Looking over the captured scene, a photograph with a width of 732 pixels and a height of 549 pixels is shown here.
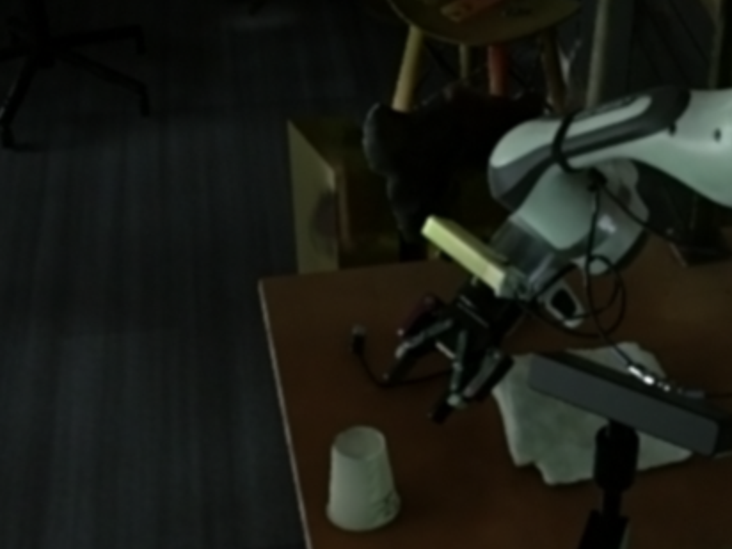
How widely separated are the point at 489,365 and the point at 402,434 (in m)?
0.207

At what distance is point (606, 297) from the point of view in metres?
1.938

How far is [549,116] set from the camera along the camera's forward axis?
154.5 centimetres

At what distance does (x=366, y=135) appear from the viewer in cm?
227.9

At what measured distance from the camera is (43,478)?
2.978 metres

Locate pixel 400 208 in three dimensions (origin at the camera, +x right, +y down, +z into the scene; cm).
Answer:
(5.5, -10.2, 234.1)

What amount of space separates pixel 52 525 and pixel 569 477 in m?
1.486

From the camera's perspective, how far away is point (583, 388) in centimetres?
108.7

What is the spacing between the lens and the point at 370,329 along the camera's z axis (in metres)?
1.900

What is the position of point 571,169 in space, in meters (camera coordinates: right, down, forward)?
(0.198, -0.102, 1.433)

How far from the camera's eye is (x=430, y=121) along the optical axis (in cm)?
222.5

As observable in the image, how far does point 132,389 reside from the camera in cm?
318.9

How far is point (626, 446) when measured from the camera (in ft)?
3.535

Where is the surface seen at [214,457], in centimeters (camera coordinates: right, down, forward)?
(-29.5, 36.1, 300.7)
